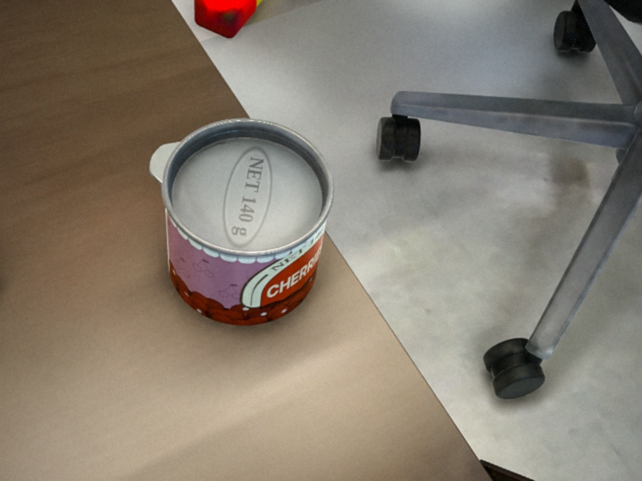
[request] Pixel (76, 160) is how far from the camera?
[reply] 44.6 centimetres
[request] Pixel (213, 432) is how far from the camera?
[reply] 38.0 centimetres
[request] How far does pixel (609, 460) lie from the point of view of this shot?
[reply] 115.2 centimetres
